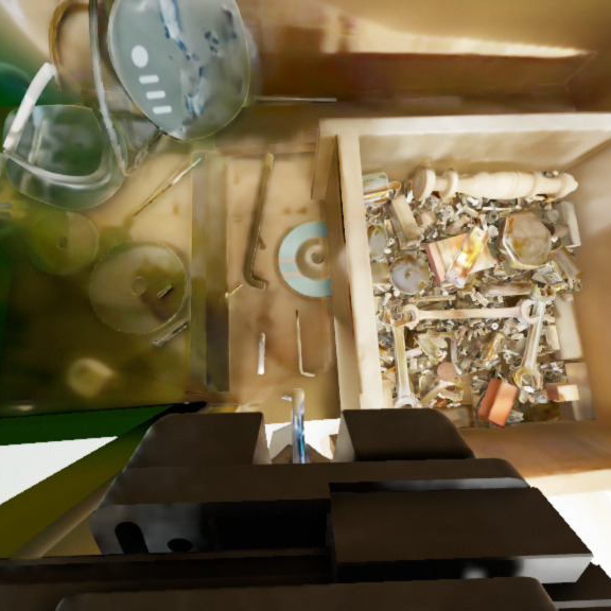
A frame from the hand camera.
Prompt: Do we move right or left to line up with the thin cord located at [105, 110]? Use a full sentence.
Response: Relative to the gripper, the thin cord located at [105, 110] is on the left.

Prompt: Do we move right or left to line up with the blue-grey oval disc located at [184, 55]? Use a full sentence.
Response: Relative to the gripper, the blue-grey oval disc located at [184, 55] is on the left.

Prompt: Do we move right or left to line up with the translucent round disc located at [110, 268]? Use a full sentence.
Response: Relative to the gripper, the translucent round disc located at [110, 268] is on the left.

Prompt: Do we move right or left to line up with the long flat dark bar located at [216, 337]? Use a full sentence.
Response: Relative to the gripper, the long flat dark bar located at [216, 337] is on the left.

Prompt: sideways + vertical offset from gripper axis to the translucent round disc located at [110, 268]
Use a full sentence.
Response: In the tool frame, pointing the fingers straight at the translucent round disc located at [110, 268] calls for a shift of 9.0 in left and 1.9 in up.

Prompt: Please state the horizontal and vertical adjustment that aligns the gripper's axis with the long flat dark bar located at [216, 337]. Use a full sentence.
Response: Aligning the claw with the long flat dark bar located at [216, 337] in gripper coordinates takes 3.8 in left and 1.2 in down.

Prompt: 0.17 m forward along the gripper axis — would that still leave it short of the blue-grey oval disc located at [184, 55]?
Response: Yes.

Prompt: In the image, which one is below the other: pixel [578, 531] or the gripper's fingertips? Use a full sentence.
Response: In the image, pixel [578, 531] is below the gripper's fingertips.

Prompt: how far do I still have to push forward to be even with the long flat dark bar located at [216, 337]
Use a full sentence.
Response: The approach depth from the fingertips to the long flat dark bar located at [216, 337] is about 7.2 in.

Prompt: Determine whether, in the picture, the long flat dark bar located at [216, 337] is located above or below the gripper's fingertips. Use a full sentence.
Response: In the picture, the long flat dark bar located at [216, 337] is above the gripper's fingertips.

